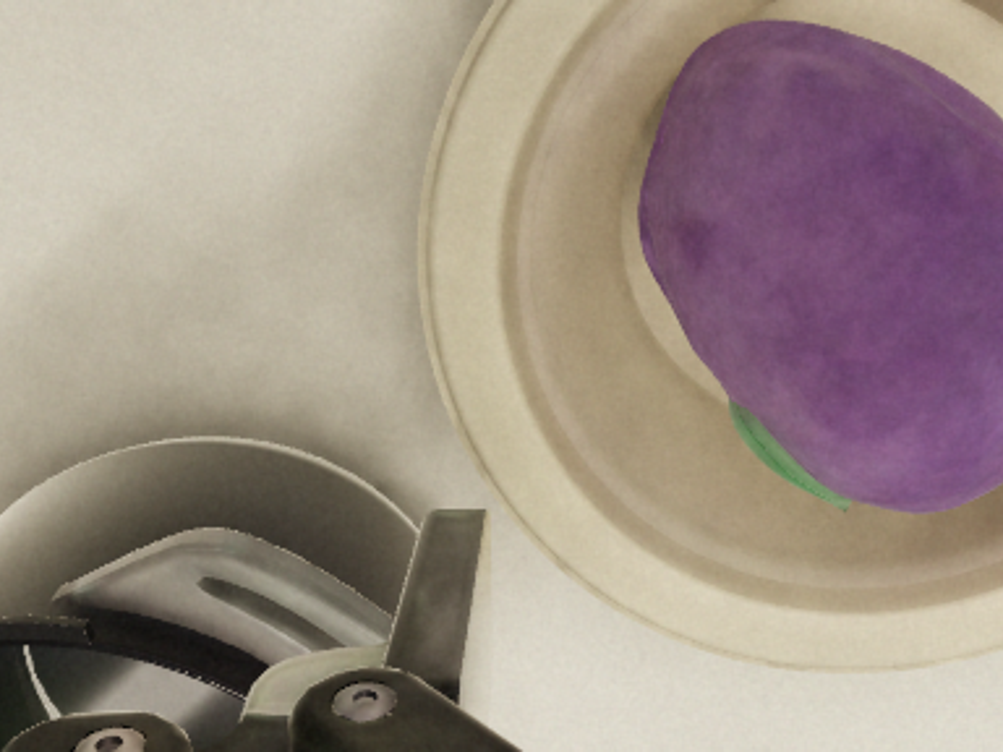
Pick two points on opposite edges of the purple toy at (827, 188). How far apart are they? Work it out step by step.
Physical size ≈ 8.7 cm
Opposite edges: (739, 24), (990, 490)
Apparent size = √((990 - 739)² + (490 - 24)²) = 529 px
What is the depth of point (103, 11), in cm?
25.7
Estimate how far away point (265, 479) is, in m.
0.26
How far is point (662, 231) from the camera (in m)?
0.23
